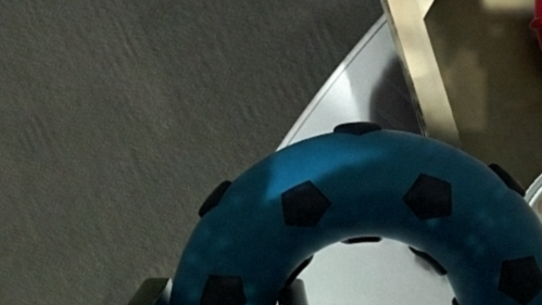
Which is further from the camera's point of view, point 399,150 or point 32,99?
point 32,99

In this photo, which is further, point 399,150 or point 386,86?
point 386,86

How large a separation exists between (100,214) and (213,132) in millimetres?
317

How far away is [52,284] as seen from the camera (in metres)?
1.450

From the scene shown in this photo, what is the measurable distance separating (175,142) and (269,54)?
0.897 feet

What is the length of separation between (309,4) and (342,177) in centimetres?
119.6

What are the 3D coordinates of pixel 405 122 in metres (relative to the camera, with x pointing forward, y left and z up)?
(0.256, -0.053, 0.012)

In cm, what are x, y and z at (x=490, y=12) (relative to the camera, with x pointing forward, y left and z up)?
(24.3, -8.2, 5.2)

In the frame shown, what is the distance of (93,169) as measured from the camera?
4.607ft

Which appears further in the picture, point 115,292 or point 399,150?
point 115,292

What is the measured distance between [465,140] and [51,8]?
1.291 meters

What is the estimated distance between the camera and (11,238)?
4.767ft

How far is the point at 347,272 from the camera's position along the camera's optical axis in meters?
0.266

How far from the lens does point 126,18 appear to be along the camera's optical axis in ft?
4.452

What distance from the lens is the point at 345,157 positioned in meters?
0.141

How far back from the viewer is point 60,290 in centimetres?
144.8

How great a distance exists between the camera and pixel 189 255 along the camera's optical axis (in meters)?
0.147

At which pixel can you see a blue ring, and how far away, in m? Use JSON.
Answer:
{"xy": [389, 172], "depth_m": 0.140}
